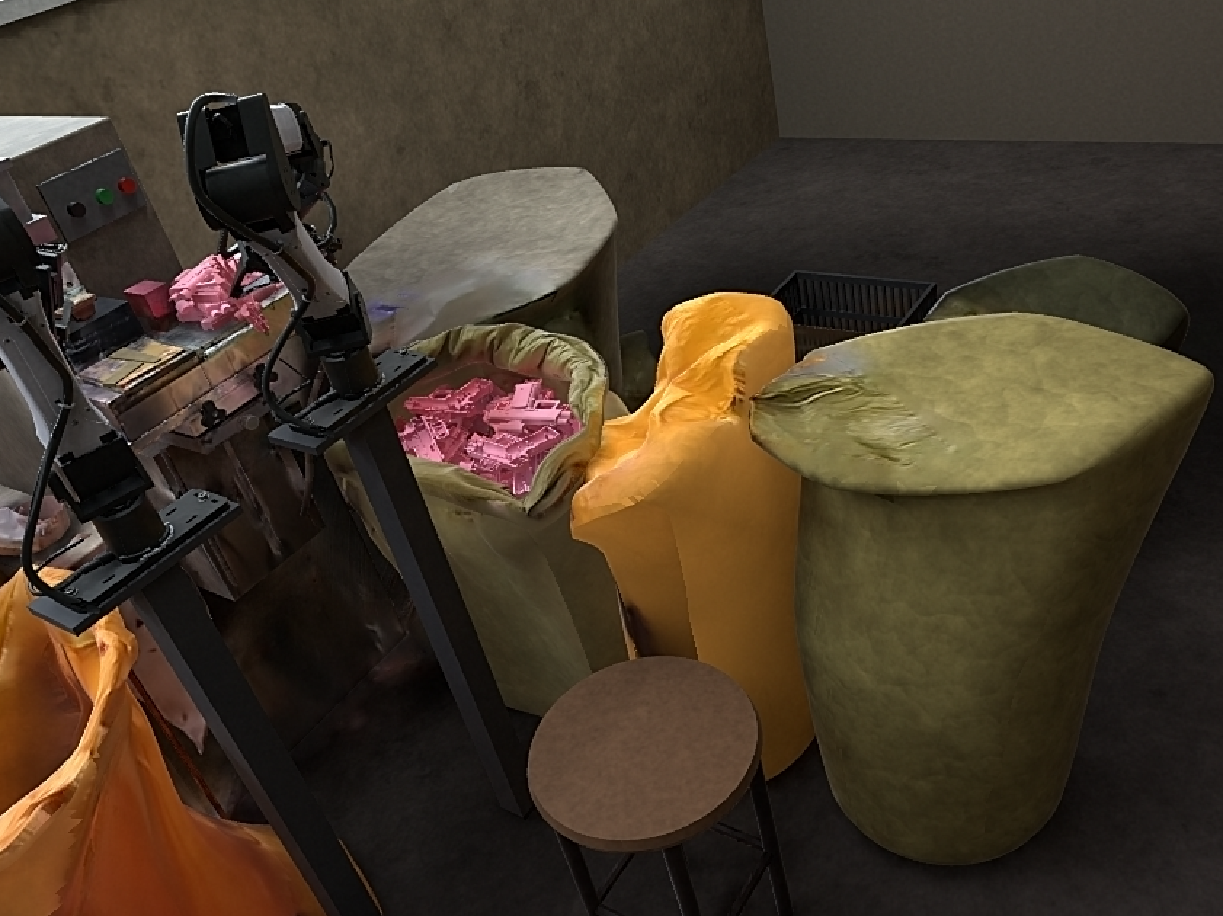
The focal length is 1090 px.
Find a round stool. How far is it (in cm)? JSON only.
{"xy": [627, 787], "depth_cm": 134.2}
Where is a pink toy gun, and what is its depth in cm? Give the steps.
Pixel: (521, 413)
Edge pixels: (488, 414), (558, 401)
Apparent span = sqrt((558 - 488)^2 + (414 - 401)^2) = 71 px
Real span ≈ 11.7 cm
Distance = focal length * real span / apparent span = 1090 * 11.7 / 71 = 179.6 cm
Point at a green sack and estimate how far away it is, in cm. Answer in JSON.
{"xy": [934, 599], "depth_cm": 146.1}
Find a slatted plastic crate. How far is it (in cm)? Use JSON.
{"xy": [819, 338], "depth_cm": 247.1}
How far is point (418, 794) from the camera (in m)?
1.994
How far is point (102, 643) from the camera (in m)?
1.361
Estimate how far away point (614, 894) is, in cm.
174.5
